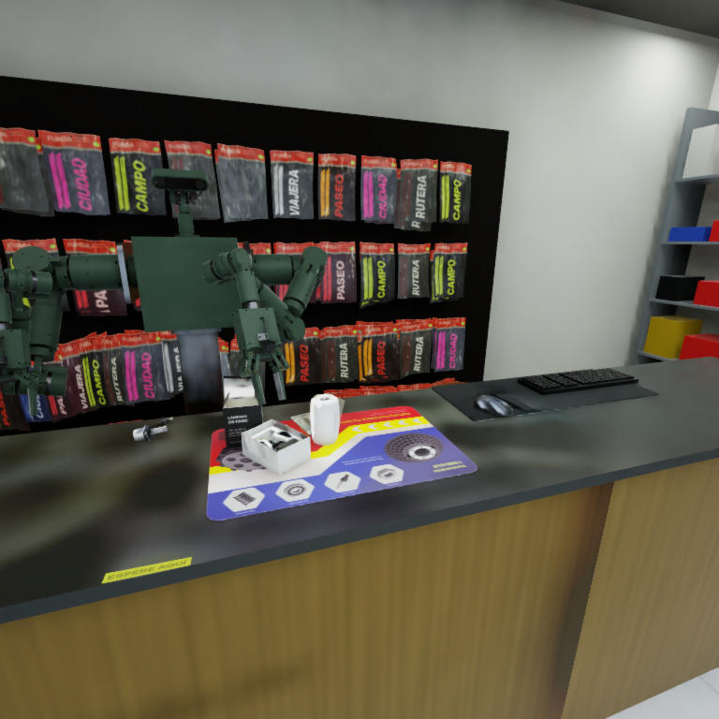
[request] what is distance of the open box seen at (277,462) to the camera
[reply] 87 centimetres
[request] how far away is the keyboard seen at (538,387) from the camera in this shot
[reply] 138 centimetres
[request] the depth at pixel (167,199)?
[reply] 211 centimetres
[request] depth of pixel (56,307)
[reply] 120 centimetres
[request] What distance is pixel (124,221) from the camera at?
[reply] 208 centimetres
